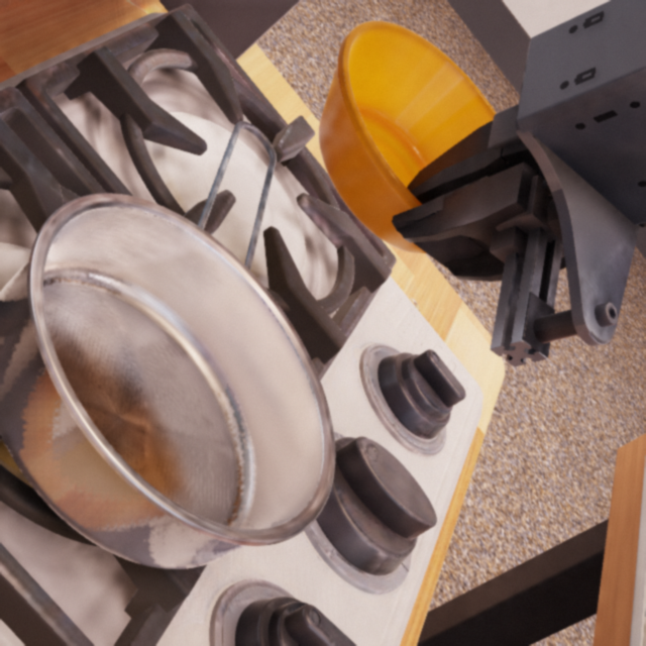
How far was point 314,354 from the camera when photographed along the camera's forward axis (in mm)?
425

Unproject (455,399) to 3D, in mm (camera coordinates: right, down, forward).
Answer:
(50, 29, 466)

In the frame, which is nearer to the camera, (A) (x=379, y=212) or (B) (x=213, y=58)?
(A) (x=379, y=212)

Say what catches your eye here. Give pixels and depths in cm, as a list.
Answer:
- stove knob (422, 394): 46.0 cm
- silver metal pan (121, 348): 32.7 cm

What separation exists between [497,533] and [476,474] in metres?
0.090

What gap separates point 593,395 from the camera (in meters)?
2.245

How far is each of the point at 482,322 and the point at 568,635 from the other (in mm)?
558

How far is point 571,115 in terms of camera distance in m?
0.264

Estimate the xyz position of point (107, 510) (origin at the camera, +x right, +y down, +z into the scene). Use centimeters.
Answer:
(-4.7, 4.1, 27.0)

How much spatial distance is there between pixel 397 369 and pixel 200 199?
10.0cm

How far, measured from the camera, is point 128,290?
339 millimetres

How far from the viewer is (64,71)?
0.400 metres

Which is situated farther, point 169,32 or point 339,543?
point 169,32

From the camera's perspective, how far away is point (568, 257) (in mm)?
276

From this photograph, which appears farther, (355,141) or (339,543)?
(339,543)

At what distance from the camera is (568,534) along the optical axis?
1.854m

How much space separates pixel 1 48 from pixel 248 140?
0.111 meters

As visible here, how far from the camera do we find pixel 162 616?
30.3 cm
